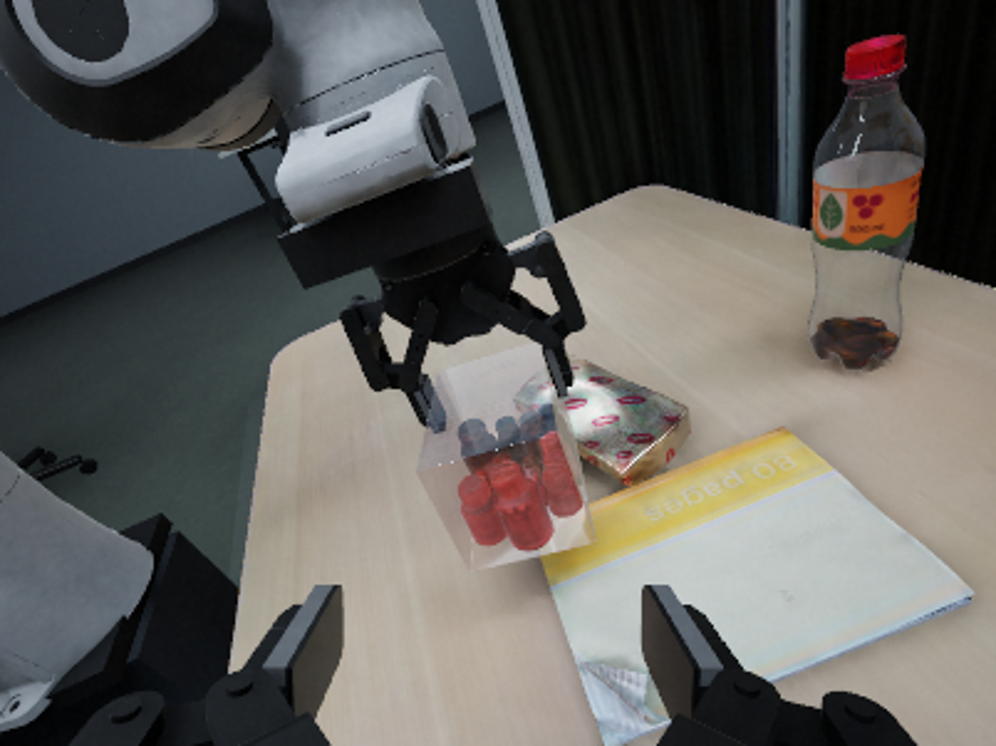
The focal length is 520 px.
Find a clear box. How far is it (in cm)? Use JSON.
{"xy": [479, 430], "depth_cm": 29.4}
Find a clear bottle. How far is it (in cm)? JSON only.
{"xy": [885, 172], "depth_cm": 32.7}
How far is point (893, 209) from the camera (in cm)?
34.1
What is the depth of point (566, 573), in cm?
35.6
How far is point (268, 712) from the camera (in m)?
0.097
